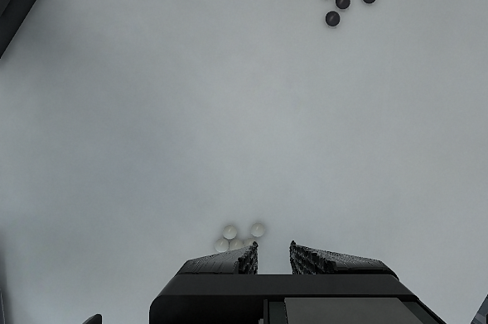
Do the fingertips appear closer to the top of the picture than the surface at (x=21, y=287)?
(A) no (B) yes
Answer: (B) yes
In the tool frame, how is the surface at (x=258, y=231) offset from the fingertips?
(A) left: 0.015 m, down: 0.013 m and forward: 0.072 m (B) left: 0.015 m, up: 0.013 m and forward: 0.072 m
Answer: (A) left: 0.015 m, down: 0.013 m and forward: 0.072 m
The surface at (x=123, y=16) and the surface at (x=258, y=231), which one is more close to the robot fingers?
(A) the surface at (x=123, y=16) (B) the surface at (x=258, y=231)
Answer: (B) the surface at (x=258, y=231)
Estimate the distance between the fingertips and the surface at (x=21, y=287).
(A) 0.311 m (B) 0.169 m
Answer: (A) 0.311 m
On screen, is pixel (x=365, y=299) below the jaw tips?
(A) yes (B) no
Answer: (A) yes
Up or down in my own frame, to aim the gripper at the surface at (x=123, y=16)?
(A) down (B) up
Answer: (B) up
